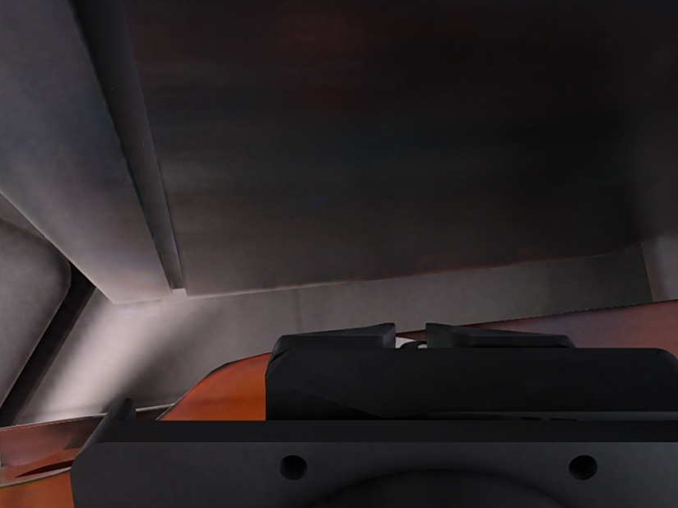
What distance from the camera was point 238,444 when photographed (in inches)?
4.17

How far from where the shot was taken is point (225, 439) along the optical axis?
10.7 cm

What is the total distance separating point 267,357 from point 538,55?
15.9cm

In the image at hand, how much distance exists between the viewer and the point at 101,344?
91.3 cm

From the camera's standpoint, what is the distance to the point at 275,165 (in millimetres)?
410

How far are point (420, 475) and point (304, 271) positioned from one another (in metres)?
0.709

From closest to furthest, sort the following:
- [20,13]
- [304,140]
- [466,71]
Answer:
[20,13] → [466,71] → [304,140]

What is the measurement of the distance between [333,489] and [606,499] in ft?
0.125

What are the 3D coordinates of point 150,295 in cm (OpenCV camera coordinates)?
(-20.7, 4.6, 85.8)

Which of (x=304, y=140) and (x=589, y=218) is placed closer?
(x=304, y=140)

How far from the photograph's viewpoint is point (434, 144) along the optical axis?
1.331ft

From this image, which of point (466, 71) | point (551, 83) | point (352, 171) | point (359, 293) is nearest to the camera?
point (466, 71)

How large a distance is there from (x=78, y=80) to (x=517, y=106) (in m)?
0.195

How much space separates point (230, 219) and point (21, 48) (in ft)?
0.903

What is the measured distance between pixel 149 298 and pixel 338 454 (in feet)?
2.650

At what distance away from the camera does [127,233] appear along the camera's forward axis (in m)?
0.538

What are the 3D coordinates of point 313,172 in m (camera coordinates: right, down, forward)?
(-0.014, -0.046, 0.432)

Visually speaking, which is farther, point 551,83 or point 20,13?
point 551,83

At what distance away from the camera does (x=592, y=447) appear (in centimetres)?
10.3

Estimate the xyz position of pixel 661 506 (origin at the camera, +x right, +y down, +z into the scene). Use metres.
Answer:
(0.045, 0.036, 0.106)

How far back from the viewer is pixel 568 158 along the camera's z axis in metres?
0.470

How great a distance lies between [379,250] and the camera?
2.406 feet

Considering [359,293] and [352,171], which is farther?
[359,293]
